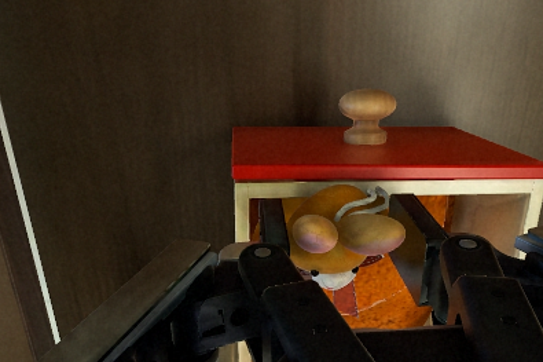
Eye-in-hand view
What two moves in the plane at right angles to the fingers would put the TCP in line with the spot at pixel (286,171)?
left by 1.5 cm and up by 1.4 cm

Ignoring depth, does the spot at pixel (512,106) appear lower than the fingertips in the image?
no

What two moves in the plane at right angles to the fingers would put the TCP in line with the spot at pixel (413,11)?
right by 5.1 cm and up by 6.1 cm

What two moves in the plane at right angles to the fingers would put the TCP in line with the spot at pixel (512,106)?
right by 10.9 cm and up by 1.7 cm

